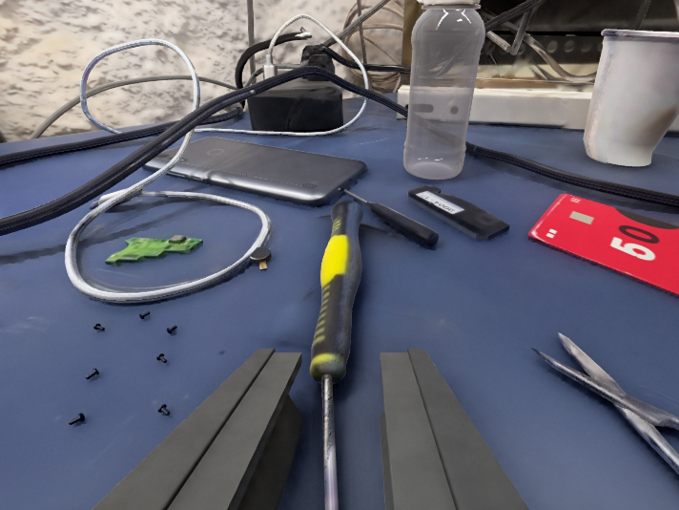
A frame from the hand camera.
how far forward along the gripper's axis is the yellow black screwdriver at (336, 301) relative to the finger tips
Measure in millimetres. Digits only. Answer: 27
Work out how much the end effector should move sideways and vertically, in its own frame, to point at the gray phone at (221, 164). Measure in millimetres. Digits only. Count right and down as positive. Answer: -96, -84
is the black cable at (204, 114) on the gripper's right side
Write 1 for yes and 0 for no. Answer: 0
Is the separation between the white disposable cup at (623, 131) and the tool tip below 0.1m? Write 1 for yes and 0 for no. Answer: 0
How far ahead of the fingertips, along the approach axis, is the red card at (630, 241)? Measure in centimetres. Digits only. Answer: 7.8
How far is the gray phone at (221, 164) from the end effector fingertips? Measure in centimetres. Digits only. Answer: 20.0
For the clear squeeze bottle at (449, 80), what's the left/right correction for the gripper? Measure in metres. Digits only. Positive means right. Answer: 0.056
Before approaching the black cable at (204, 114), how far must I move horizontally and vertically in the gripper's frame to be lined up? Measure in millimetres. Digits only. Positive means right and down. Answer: -87, -107
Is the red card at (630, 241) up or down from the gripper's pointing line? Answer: up
